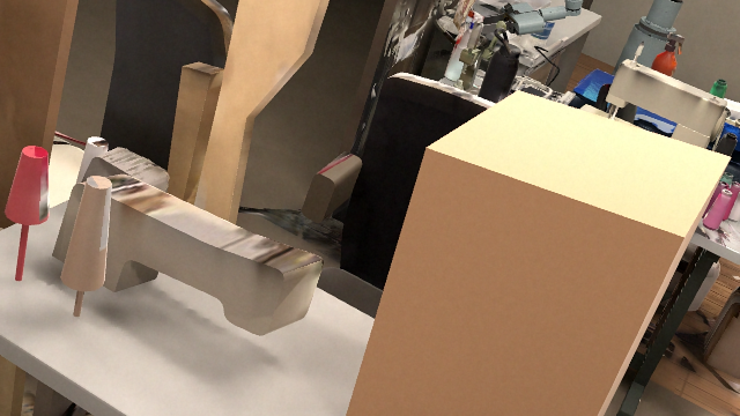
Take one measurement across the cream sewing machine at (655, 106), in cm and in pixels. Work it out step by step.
Physical size ≈ 31.2 cm
Opposite edges: (614, 77), (708, 144)
Size in pixels = √((708 - 614)² + (144 - 77)²) = 115 px
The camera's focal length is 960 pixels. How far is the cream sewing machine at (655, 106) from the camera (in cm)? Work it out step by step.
Depth = focal length × physical size / size in pixels = 960 × 31.2 / 115 = 260.5 cm
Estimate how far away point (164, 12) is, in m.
2.350
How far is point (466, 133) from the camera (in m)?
1.431
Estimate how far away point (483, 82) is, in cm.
283.0
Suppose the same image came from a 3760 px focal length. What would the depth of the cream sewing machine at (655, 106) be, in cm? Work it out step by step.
Depth = focal length × physical size / size in pixels = 3760 × 31.2 / 115 = 1020.1 cm
